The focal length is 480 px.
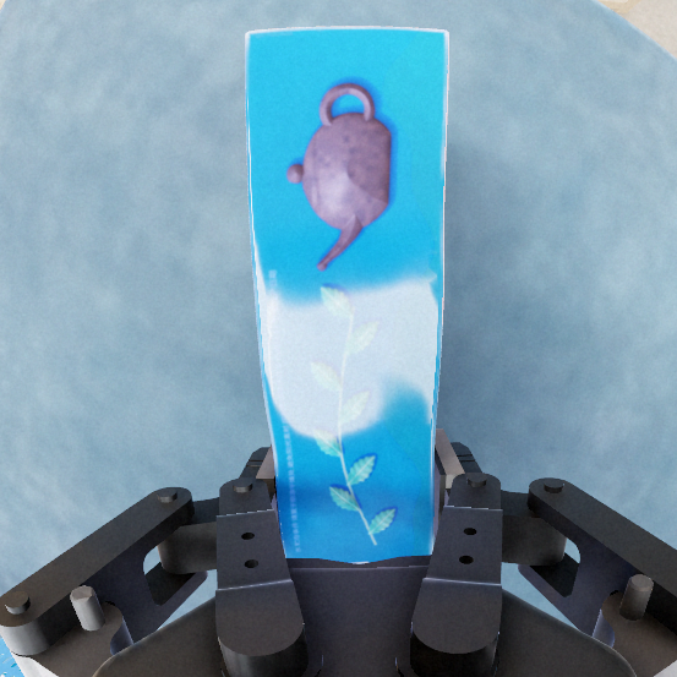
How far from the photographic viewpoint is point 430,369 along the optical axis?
114 mm

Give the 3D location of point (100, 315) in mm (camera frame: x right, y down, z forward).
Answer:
(-120, -13, 221)

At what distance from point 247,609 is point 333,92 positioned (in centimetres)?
10.6

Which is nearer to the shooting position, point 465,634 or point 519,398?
point 465,634

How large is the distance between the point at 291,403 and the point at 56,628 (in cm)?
7.3

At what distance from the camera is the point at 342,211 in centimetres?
10.8

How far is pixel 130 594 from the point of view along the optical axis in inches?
3.25

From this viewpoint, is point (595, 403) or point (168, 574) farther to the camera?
point (595, 403)

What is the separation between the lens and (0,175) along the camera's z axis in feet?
0.692

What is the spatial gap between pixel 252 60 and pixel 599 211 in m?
0.173

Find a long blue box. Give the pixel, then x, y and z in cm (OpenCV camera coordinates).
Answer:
(347, 397), at (0.2, 1.4, 11.5)

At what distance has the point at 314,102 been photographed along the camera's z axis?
103 millimetres

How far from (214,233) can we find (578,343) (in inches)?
7.04

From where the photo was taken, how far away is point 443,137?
103 millimetres

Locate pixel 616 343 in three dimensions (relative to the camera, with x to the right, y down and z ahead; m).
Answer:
(0.137, 0.000, 0.207)

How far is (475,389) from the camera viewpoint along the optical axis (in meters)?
0.215

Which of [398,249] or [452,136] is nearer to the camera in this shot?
[398,249]

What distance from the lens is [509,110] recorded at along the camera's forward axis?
0.192 m
